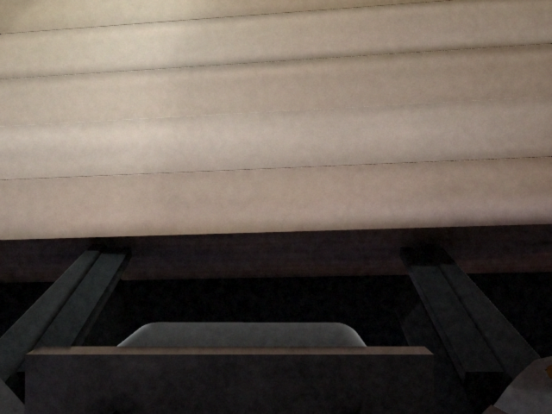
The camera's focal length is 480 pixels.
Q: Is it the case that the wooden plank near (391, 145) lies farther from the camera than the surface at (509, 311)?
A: no
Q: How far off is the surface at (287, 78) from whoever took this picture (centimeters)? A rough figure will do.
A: 15 cm
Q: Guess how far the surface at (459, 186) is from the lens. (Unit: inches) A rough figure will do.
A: 5 in
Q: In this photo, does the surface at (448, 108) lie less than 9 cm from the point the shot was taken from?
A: no
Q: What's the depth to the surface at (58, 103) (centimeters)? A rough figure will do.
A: 16 cm
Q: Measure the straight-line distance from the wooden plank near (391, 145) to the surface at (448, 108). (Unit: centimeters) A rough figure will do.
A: 2 cm
